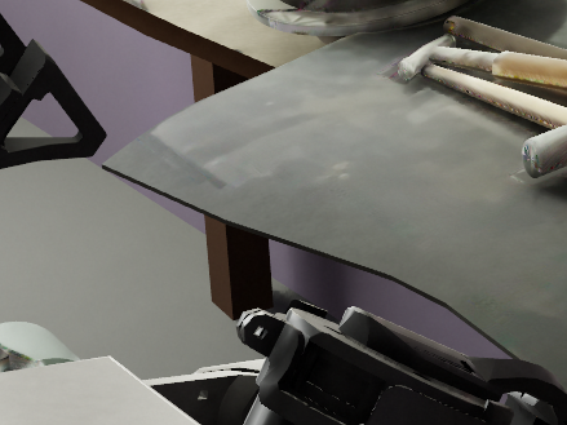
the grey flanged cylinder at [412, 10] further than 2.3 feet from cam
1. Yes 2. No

1. Yes

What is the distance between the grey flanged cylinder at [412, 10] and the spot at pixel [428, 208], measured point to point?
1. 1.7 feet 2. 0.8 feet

2. 0.8 feet

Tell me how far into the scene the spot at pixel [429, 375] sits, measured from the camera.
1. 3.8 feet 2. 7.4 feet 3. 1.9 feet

3. 1.9 feet

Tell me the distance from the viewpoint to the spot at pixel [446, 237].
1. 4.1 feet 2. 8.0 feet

1. 4.1 feet

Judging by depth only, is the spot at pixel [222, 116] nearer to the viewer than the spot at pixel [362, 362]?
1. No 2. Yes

1. No

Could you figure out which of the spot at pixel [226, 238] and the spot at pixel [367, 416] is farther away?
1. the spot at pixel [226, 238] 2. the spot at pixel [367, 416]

1. the spot at pixel [226, 238]

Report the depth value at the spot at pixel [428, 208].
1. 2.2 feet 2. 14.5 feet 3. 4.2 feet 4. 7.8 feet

3. 4.2 feet

